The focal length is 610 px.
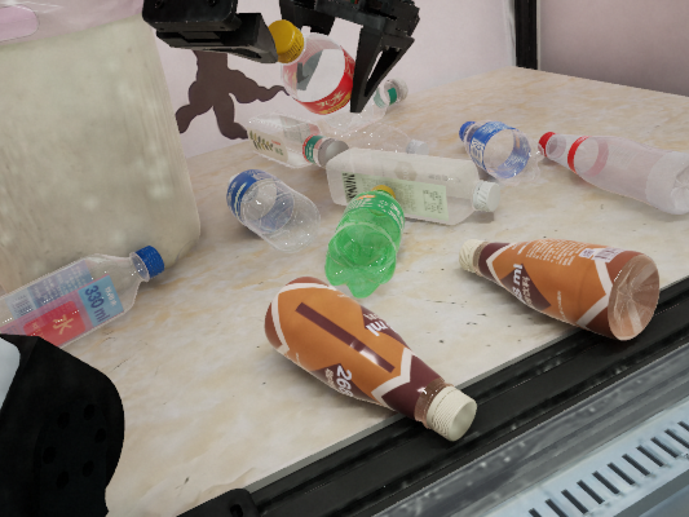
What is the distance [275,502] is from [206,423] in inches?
3.45

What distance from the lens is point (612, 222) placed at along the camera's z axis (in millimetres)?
573

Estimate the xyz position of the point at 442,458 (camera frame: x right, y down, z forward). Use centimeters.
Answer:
(6.0, 12.2, 37.2)

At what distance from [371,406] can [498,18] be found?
1.016m

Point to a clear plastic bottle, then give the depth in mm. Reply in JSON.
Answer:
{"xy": [266, 200], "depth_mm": 612}

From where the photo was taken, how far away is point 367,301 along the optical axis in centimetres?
52.7

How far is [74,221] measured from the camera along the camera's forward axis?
571 mm

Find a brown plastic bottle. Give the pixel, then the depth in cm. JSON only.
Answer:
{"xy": [548, 273], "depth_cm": 42.9}

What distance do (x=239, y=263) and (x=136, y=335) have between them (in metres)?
0.132

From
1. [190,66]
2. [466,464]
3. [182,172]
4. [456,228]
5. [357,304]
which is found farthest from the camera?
[190,66]

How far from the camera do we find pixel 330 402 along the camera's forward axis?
0.424 metres

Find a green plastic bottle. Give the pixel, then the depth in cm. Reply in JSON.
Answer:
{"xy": [352, 255], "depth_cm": 50.8}

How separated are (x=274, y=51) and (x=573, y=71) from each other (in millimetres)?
866

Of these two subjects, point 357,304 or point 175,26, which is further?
point 357,304

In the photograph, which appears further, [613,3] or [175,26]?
[613,3]

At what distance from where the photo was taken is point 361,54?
517mm

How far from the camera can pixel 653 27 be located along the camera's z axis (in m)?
0.952

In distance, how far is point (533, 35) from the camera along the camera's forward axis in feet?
3.880

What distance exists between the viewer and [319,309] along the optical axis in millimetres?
416

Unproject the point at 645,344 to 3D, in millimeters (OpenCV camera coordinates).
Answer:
(210, 60, 419)
